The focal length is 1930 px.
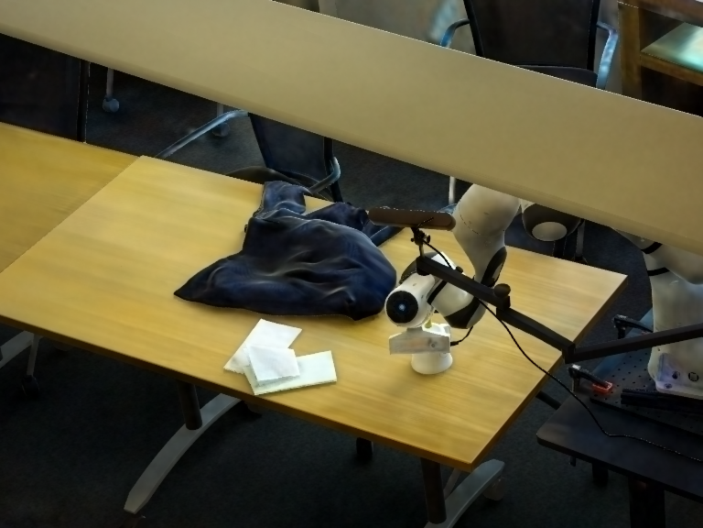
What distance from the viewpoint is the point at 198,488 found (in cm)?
534.8

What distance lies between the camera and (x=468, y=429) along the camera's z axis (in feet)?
13.98

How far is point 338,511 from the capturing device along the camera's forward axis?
519.9 cm

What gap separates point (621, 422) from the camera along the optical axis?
13.443ft

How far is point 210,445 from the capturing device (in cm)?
549.7

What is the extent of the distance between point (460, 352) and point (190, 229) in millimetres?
938

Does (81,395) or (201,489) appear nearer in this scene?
(201,489)

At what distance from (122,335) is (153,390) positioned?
1046 mm

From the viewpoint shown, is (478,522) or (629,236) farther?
(478,522)

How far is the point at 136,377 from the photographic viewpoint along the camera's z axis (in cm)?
580.5

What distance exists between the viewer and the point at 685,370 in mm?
4054

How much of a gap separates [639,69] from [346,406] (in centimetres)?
183.8

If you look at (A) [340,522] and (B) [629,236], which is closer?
(B) [629,236]

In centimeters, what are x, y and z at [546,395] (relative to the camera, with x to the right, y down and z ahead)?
(49.8, 33.6, 494.7)

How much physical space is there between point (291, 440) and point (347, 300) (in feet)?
3.17

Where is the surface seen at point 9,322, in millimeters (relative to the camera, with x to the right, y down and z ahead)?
(-858, 146, 4852)

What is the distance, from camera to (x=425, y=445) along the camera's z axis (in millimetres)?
4236
